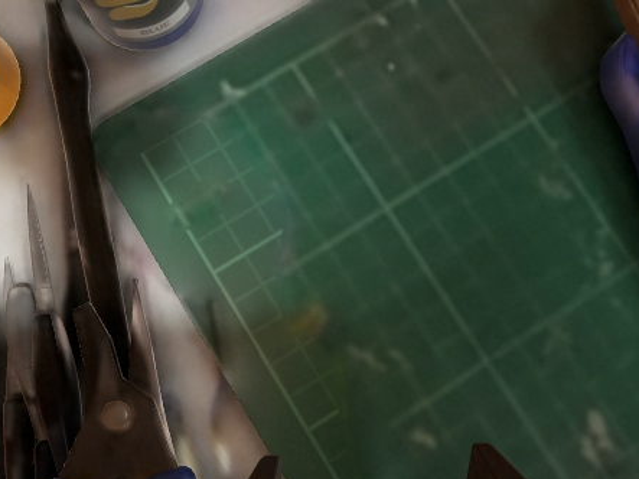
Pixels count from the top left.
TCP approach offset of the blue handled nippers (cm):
2.6
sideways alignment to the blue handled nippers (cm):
left by 5.7
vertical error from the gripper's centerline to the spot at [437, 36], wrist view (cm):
up by 6.3
